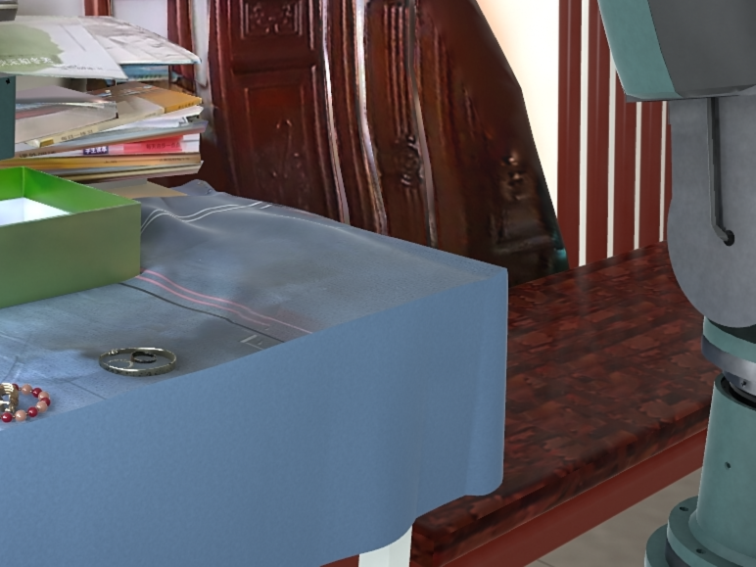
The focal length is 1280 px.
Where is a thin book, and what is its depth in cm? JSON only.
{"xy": [24, 151], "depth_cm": 139.0}
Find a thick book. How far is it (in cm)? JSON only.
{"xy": [45, 115], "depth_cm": 139.7}
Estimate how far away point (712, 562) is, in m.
0.818
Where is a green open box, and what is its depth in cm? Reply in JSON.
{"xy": [21, 259], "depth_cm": 114.8}
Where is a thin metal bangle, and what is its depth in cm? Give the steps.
Pixel: (112, 368)
Edge pixels: (97, 362), (176, 362)
Apparent span = 176 - 97 = 79 px
Actual span ≈ 6.1 cm
Distance = focal length · actual span / apparent span = 1280 · 6.1 / 79 = 98.8 cm
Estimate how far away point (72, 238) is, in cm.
118.2
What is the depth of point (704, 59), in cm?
71.4
